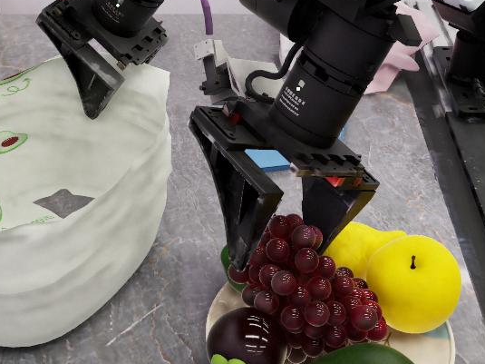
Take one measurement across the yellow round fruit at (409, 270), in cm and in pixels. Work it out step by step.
Real size ≈ 7.9 cm
Endpoints: (394, 240), (438, 326)
Size in pixels = √((438 − 394)² + (326 − 240)²) = 97 px
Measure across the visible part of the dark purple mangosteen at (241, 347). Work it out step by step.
Real size ≈ 6.3 cm
Endpoints: (206, 347), (287, 347)
Size in pixels = 287 − 206 = 81 px
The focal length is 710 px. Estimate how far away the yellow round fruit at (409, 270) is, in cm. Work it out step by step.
Depth = focal length × real size / size in pixels = 710 × 7.9 / 97 = 57.8 cm
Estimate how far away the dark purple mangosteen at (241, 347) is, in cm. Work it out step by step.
Depth = focal length × real size / size in pixels = 710 × 6.3 / 81 = 55.2 cm
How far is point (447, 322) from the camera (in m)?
0.614
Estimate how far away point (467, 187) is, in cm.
81.2
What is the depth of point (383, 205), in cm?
77.7
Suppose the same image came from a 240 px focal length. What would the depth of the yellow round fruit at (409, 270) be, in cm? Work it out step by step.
Depth = focal length × real size / size in pixels = 240 × 7.9 / 97 = 19.5 cm
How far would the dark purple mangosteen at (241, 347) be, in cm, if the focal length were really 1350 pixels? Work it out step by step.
Depth = focal length × real size / size in pixels = 1350 × 6.3 / 81 = 105.0 cm
